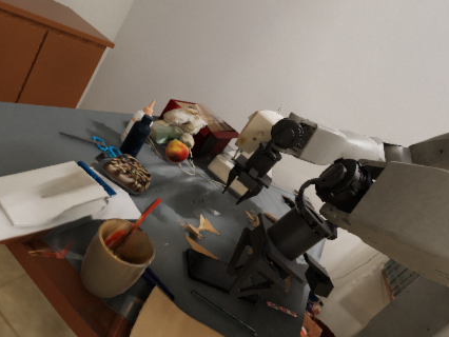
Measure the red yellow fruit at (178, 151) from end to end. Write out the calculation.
Real span ≈ 6.9 cm
Edges: (165, 151), (188, 151)
Span in the image = 188 - 165 = 23 px
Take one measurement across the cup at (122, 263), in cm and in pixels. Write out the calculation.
Real span ≈ 8.4 cm
Edges: (89, 245), (142, 274)
Span in the image = √((142 - 89)² + (274 - 245)²) = 60 px
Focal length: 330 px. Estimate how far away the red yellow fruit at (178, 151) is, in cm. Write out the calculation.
Depth = focal length × real span / span in the image = 330 × 6.9 / 23 = 99.0 cm
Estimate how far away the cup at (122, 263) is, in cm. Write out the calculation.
Depth = focal length × real span / span in the image = 330 × 8.4 / 60 = 46.2 cm
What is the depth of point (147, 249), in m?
0.496
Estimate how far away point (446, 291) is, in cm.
66.2
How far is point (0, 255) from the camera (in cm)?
144.3
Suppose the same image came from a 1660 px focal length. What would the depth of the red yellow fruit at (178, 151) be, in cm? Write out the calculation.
Depth = focal length × real span / span in the image = 1660 × 6.9 / 23 = 498.0 cm
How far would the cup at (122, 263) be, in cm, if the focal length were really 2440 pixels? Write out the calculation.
Depth = focal length × real span / span in the image = 2440 × 8.4 / 60 = 341.6 cm
